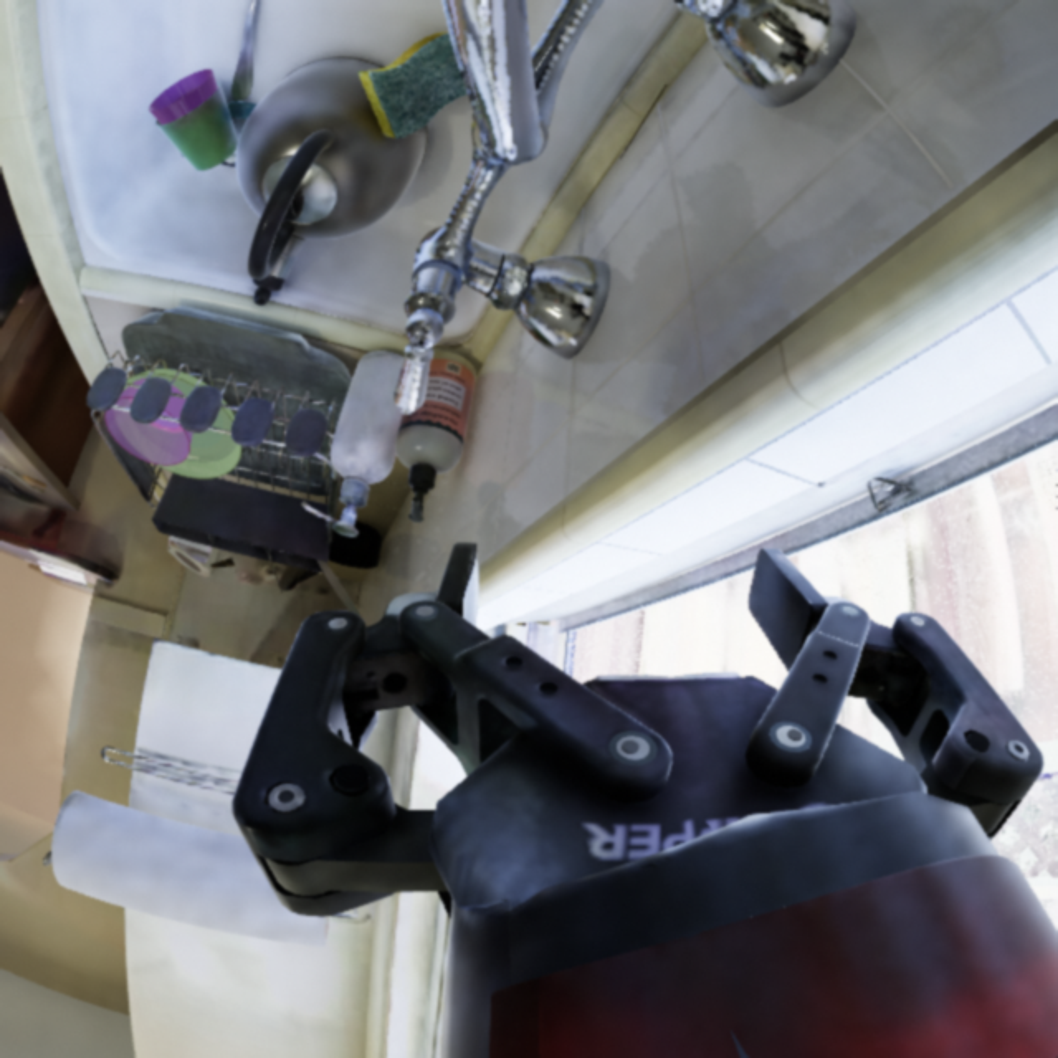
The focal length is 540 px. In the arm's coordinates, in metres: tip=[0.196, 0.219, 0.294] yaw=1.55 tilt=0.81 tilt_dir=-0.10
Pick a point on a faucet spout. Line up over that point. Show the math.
Faucet spout: at (501, 93)
Spot straight below the gripper: (616, 105)
Gap right in the image ≈ -0.053 m
Gap up in the image ≈ 0.082 m
Image right, in the arm's axes = (cos(yaw), sin(yaw)) = (cos(1.55), sin(1.55)) = (0.021, 1.000)
Image up, in the arm's axes = (-sin(yaw), cos(yaw)) = (-1.000, 0.021)
Move = gap right * image right + gap up * image up = -0.053 * (0.021, 1.000) + 0.082 * (-1.000, 0.021) = (-0.083, -0.051) m
Target = tip + move = (0.196, 0.219) + (-0.083, -0.051) = (0.113, 0.168) m
Distance to move = sqrt((-0.083)^2 + (-0.051)^2) = 0.097 m
Lined up before moving (within 0.02 m)? 0.097 >= 0.02, so no
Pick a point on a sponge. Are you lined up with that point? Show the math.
Sponge: at (400, 86)
Spot straight below the gripper: (616, 105)
Gap right in the image ≈ -0.177 m
Gap up in the image ≈ -0.018 m, ignoring height (the point only appears above the landing spot because of the viewpoint)
Image right, in the arm's axes = (cos(yaw), sin(yaw)) = (cos(1.55), sin(1.55)) = (0.021, 1.000)
Image up, in the arm's axes = (-sin(yaw), cos(yaw)) = (-1.000, 0.021)
Move = gap right * image right + gap up * image up = -0.177 * (0.021, 1.000) + (-0.018) * (-1.000, 0.021) = (0.014, -0.177) m
Target = tip + move = (0.196, 0.219) + (0.014, -0.177) = (0.210, 0.042) m
Distance to move = sqrt(0.014^2 + (-0.177)^2) = 0.178 m
Lined up (within 0.02 m)? 0.178 >= 0.02, so no
